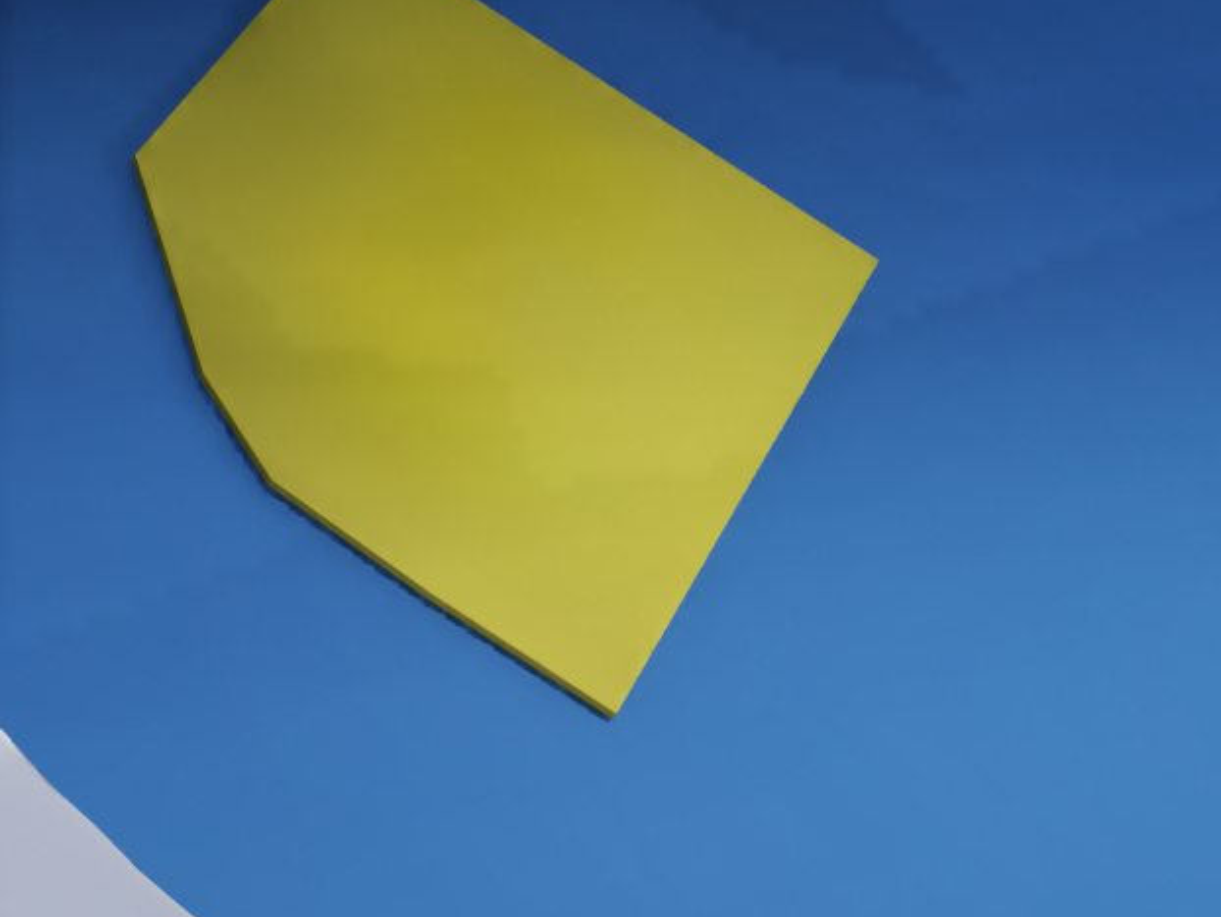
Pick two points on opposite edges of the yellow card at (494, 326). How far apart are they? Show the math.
True size ≈ 7.0 cm
Opposite edges: (169, 115), (745, 489)
Size in pixels = √((745 − 169)² + (489 − 115)²) = 687 px
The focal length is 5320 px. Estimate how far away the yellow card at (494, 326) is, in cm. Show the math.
Distance = focal length × true size / size in pixels = 5320 × 7.0 / 687 = 54.2 cm
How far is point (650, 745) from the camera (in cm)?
50.8
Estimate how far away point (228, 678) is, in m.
0.483
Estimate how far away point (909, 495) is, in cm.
56.1
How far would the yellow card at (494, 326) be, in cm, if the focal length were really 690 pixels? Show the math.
Distance = focal length × true size / size in pixels = 690 × 7.0 / 687 = 7.0 cm
